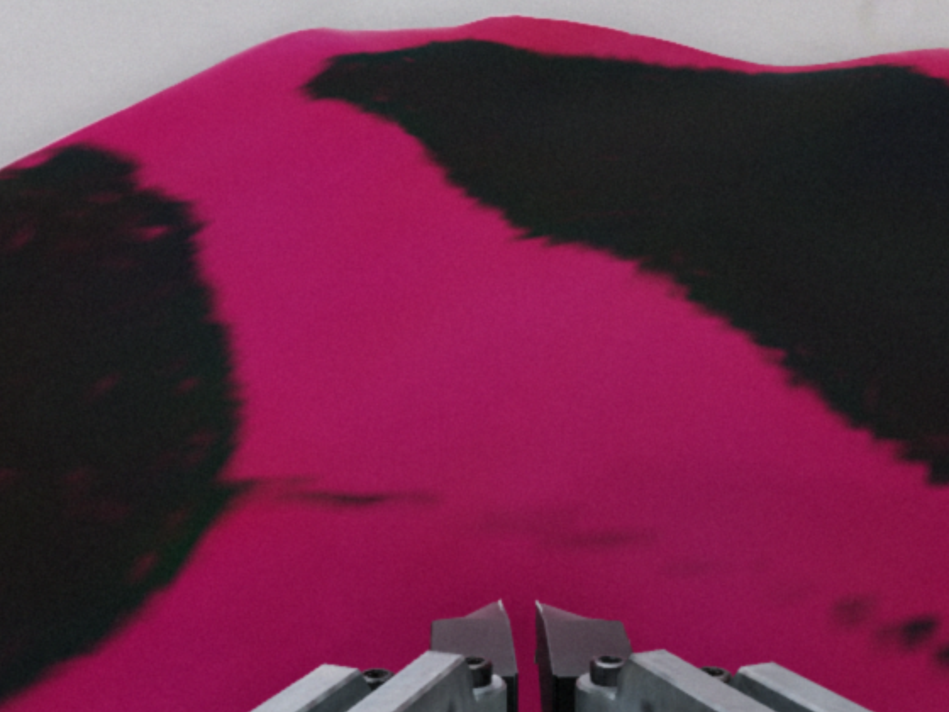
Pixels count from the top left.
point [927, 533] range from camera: 264 mm
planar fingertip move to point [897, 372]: right by 95 mm; up by 41 mm
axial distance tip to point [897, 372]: 61 mm
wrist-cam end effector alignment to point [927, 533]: right by 92 mm; up by 8 mm
